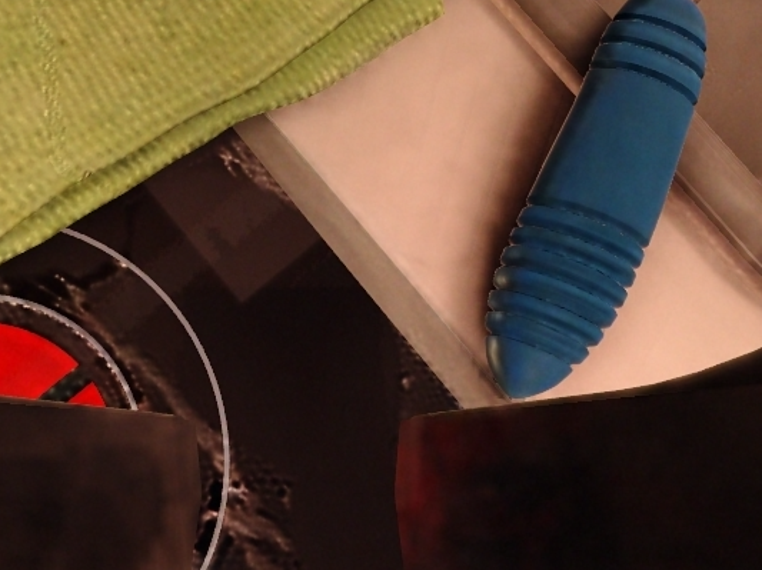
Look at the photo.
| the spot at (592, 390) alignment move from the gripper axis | right 6 cm, down 3 cm |
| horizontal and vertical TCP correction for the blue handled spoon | right 6 cm, up 1 cm |
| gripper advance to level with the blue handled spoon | 7 cm |
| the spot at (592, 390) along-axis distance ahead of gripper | 5 cm |
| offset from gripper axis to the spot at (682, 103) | right 7 cm, up 2 cm |
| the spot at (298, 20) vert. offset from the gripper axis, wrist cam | up 3 cm |
